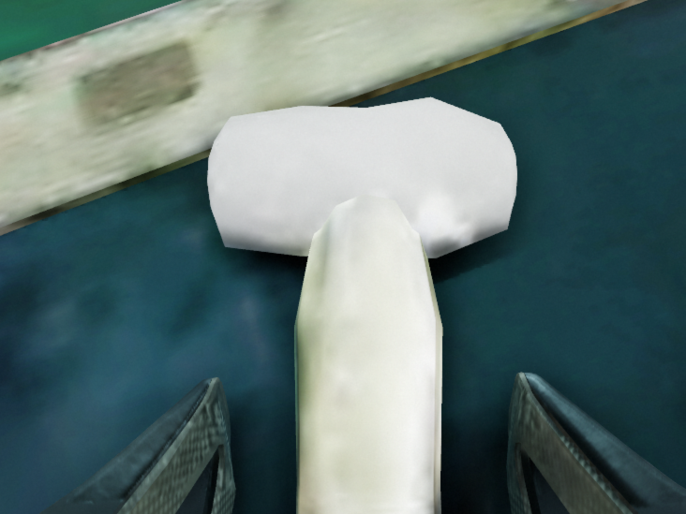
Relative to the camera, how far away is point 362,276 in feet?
0.294

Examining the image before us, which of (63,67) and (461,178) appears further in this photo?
(63,67)

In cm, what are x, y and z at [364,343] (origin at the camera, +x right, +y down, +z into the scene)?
(0.4, 1.4, 8.6)

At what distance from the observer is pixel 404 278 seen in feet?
0.297

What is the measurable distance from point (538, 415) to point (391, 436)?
23mm

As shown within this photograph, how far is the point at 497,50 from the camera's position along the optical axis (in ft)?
0.439

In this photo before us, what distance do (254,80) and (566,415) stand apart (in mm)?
105

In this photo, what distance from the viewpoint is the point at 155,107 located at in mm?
131

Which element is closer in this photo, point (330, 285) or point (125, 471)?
point (125, 471)

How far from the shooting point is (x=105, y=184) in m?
0.124

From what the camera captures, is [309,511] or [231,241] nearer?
[309,511]

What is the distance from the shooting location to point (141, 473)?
0.219 ft

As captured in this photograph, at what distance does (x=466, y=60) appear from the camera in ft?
0.436

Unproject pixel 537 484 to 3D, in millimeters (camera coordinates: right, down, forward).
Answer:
(33, 39, 87)

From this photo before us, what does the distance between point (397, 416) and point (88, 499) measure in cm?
4.5

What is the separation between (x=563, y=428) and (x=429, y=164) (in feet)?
0.159

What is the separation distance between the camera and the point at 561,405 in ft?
0.270
